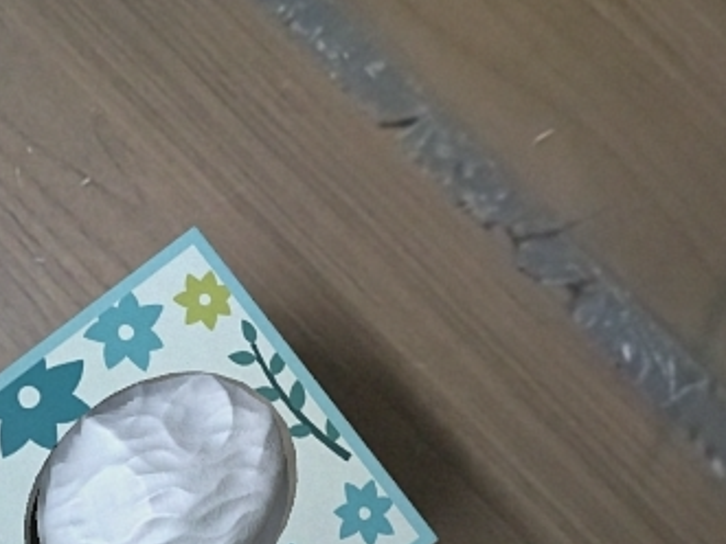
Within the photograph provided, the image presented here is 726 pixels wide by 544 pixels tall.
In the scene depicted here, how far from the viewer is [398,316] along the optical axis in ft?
2.54

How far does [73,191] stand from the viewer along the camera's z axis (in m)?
0.78

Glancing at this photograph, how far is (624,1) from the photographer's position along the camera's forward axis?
799 millimetres

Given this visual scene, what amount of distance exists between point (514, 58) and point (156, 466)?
0.782 ft

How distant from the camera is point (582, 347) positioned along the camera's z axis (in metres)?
0.78

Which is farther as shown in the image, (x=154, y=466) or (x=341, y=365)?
(x=341, y=365)

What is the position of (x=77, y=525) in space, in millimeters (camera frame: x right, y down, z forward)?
(-78, 69, 625)

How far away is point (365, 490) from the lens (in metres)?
0.64

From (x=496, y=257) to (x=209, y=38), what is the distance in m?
0.12

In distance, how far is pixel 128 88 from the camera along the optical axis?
784mm

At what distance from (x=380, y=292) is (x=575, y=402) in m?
0.07

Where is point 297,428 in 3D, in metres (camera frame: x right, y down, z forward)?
(-0.018, 0.043, 0.637)

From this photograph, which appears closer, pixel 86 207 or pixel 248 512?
pixel 248 512

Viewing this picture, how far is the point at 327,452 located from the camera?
636mm

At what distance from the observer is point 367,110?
2.582 ft

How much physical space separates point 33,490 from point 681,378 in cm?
24.1
